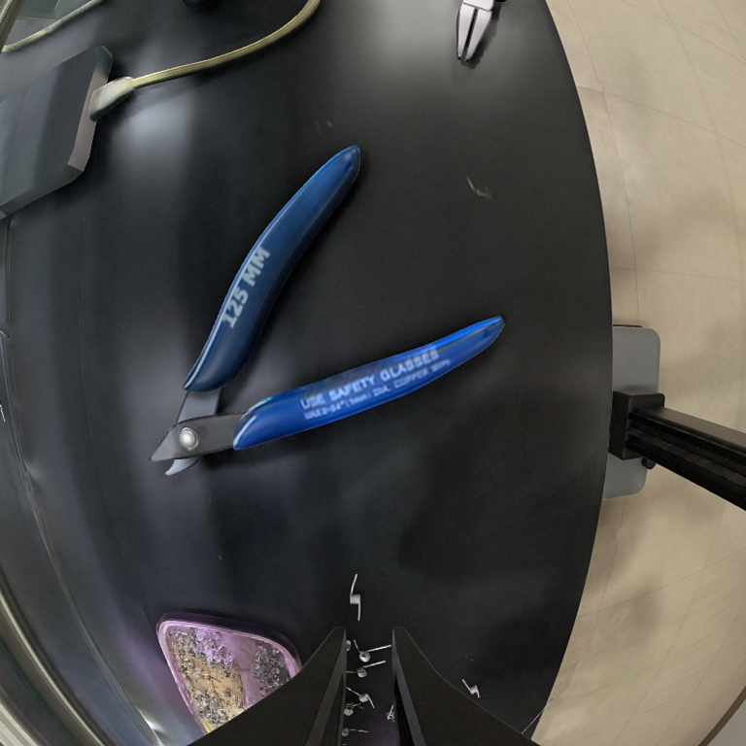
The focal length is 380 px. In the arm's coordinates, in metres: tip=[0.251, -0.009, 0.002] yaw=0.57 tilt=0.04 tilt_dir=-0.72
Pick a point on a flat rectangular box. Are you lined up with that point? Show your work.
Flat rectangular box: at (43, 126)
Spot straight below the gripper: (368, 570)
Error right in the image: about -0.145 m
Error up in the image: about 0.188 m
Image right, in the arm's axes = (cos(yaw), sin(yaw)) = (cos(0.57), sin(0.57)) = (0.842, 0.540)
Image up, in the arm's axes = (-sin(yaw), cos(yaw)) = (-0.540, 0.842)
Move = error right * image right + error up * image up = -0.145 * (0.842, 0.540) + 0.188 * (-0.540, 0.842) = (-0.224, 0.080) m
New position = tip + move = (0.251, -0.009) + (-0.224, 0.080) = (0.027, 0.071) m
Distance to move = sqrt((-0.224)^2 + 0.080^2) = 0.238 m
Lined up (within 0.02 m)? 0.238 >= 0.02, so no
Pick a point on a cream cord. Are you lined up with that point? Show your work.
Cream cord: at (107, 99)
Spot straight below the gripper: (368, 570)
Error right in the image: about -0.107 m
Error up in the image: about 0.190 m
Image right, in the arm's axes = (cos(yaw), sin(yaw)) = (cos(0.57), sin(0.57)) = (0.842, 0.540)
Image up, in the arm's axes = (-sin(yaw), cos(yaw)) = (-0.540, 0.842)
Move = error right * image right + error up * image up = -0.107 * (0.842, 0.540) + 0.190 * (-0.540, 0.842) = (-0.193, 0.102) m
New position = tip + move = (0.251, -0.009) + (-0.193, 0.102) = (0.058, 0.093) m
Distance to move = sqrt((-0.193)^2 + 0.102^2) = 0.218 m
Lined up (within 0.02 m)? 0.218 >= 0.02, so no
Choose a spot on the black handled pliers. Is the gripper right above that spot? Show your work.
Black handled pliers: at (474, 8)
Spot straight below the gripper: (368, 570)
Error right in the image: about 0.041 m
Error up in the image: about 0.222 m
Image right, in the arm's axes = (cos(yaw), sin(yaw)) = (cos(0.57), sin(0.57)) = (0.842, 0.540)
Image up, in the arm's axes = (-sin(yaw), cos(yaw)) = (-0.540, 0.842)
Move = error right * image right + error up * image up = 0.041 * (0.842, 0.540) + 0.222 * (-0.540, 0.842) = (-0.085, 0.209) m
New position = tip + move = (0.251, -0.009) + (-0.085, 0.209) = (0.166, 0.200) m
Distance to move = sqrt((-0.085)^2 + 0.209^2) = 0.226 m
Lined up (within 0.02 m)? 0.226 >= 0.02, so no
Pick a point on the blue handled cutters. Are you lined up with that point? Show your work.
Blue handled cutters: at (305, 208)
Spot straight below the gripper: (368, 570)
Error right in the image: about -0.020 m
Error up in the image: about 0.129 m
Image right, in the arm's axes = (cos(yaw), sin(yaw)) = (cos(0.57), sin(0.57)) = (0.842, 0.540)
Image up, in the arm's axes = (-sin(yaw), cos(yaw)) = (-0.540, 0.842)
Move = error right * image right + error up * image up = -0.020 * (0.842, 0.540) + 0.129 * (-0.540, 0.842) = (-0.086, 0.098) m
New position = tip + move = (0.251, -0.009) + (-0.086, 0.098) = (0.165, 0.089) m
Distance to move = sqrt((-0.086)^2 + 0.098^2) = 0.130 m
Lined up (within 0.02 m)? 0.130 >= 0.02, so no
